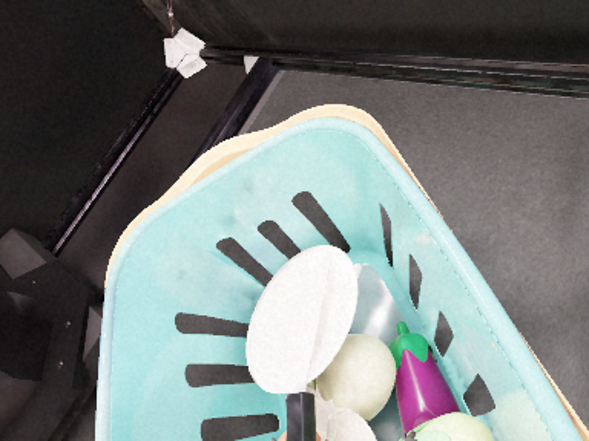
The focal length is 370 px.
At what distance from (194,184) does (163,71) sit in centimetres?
39.0

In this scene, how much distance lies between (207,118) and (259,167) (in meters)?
0.287

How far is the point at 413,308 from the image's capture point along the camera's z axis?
25.3 cm

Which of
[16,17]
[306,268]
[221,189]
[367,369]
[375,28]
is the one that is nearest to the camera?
[367,369]

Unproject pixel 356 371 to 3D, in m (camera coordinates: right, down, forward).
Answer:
(0.034, 0.082, 0.203)

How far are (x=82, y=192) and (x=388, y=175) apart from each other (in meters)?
0.463

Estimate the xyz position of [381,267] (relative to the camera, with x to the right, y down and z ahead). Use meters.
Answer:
(0.066, 0.035, 0.281)

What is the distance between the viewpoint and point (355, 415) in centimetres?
20.3

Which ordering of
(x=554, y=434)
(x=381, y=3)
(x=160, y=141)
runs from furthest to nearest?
(x=160, y=141), (x=381, y=3), (x=554, y=434)

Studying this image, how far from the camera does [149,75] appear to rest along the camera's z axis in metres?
0.531

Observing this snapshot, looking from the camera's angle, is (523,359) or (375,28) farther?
(375,28)

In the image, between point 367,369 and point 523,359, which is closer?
point 523,359

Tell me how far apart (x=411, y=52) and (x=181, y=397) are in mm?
333

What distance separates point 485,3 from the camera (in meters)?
0.264

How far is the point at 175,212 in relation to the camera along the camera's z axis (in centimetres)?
22.9

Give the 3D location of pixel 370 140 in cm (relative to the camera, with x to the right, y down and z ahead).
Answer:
(3.7, -3.9, 17.8)

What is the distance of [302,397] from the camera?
0.627 feet

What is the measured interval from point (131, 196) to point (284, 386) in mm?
353

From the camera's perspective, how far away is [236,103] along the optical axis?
1.395 ft

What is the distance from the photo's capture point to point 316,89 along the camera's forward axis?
0.402m

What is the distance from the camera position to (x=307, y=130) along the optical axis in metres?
0.203

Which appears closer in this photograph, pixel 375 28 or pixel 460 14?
pixel 460 14

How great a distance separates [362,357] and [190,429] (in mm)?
102
